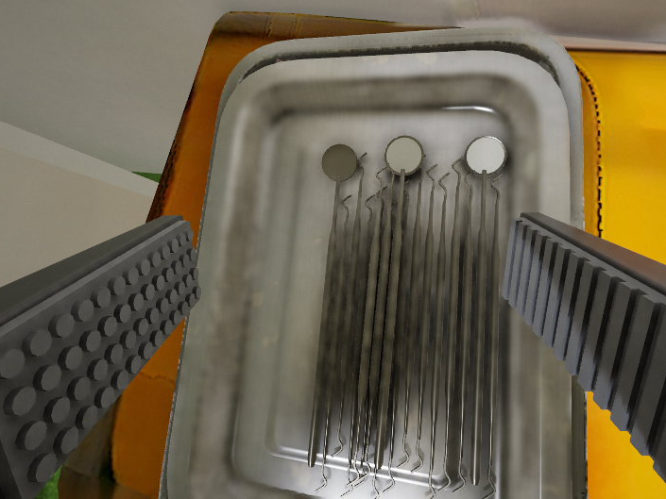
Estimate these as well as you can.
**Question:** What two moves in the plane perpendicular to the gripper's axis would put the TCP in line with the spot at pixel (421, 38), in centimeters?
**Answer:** Aligning the claw with the spot at pixel (421, 38) in gripper coordinates takes 4.1 cm to the right and 7.9 cm up.

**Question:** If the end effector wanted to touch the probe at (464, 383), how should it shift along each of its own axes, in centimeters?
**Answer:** It's 5.4 cm to the right, 8.7 cm down and 4.5 cm forward in the gripper's frame.

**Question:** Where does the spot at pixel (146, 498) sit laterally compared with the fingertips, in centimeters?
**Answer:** Something like 12.1 cm to the left.

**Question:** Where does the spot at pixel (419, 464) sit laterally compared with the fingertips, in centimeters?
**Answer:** Something like 3.2 cm to the right.

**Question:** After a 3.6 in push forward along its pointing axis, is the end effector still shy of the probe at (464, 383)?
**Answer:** No

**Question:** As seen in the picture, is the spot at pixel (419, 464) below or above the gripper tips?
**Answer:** The spot at pixel (419, 464) appears below the gripper tips in the picture.

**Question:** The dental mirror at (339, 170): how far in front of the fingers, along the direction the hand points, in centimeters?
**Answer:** I'd say 10.9 cm.

